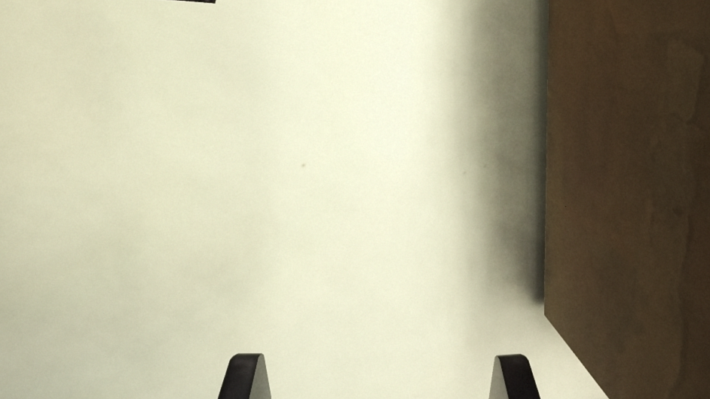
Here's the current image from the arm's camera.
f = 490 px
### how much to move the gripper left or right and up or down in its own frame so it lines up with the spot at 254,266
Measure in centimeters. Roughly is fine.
left: 6, down: 6

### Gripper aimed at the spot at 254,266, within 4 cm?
No.

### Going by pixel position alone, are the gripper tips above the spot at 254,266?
No.

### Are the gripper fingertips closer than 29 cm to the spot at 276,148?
Yes.

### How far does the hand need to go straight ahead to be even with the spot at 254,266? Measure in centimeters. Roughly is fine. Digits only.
10

